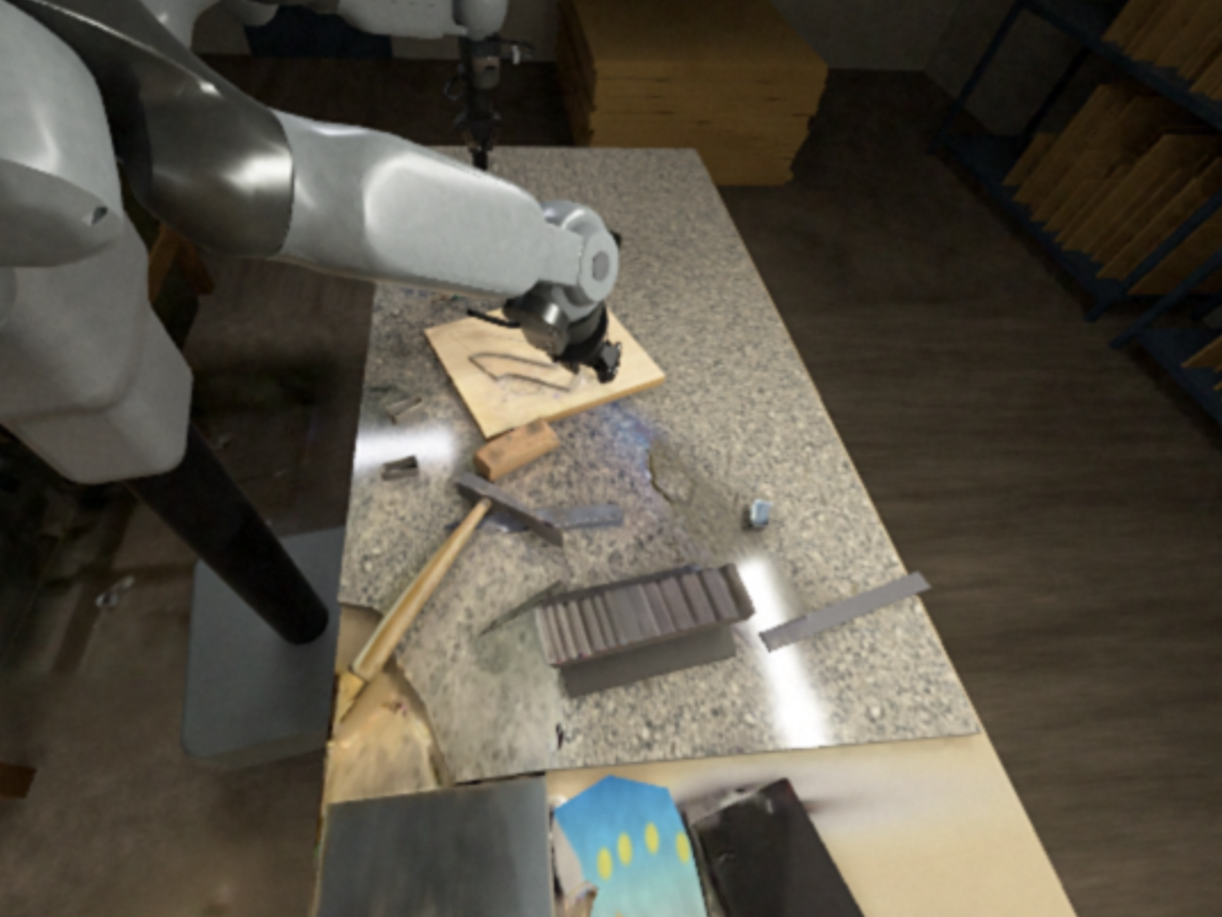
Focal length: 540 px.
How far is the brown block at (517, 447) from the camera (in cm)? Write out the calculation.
True size ≈ 12.4 cm
Edge pixels: (478, 468), (551, 430)
Apparent size = sqrt((551 - 478)^2 + (468 - 430)^2) = 82 px
Depth = focal length * true size / apparent size = 540 * 12.4 / 82 = 81.7 cm
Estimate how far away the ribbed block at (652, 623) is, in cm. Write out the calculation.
True size ≈ 24.7 cm
Edge pixels: (545, 651), (749, 598)
Apparent size = sqrt((749 - 545)^2 + (651 - 598)^2) = 211 px
Depth = focal length * true size / apparent size = 540 * 24.7 / 211 = 63.2 cm
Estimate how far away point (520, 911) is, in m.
0.516
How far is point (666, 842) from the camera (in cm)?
56.9
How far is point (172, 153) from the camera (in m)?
0.234
